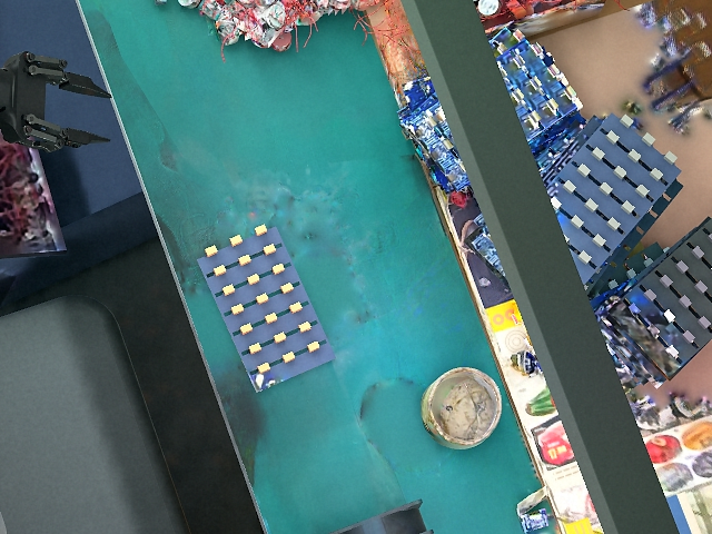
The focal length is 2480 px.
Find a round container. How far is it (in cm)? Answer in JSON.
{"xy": [448, 404], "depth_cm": 274.2}
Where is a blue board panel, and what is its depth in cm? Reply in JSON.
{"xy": [265, 305], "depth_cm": 275.6}
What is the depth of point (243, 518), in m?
3.450
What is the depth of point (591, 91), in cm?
281.8
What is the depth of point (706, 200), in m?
2.799
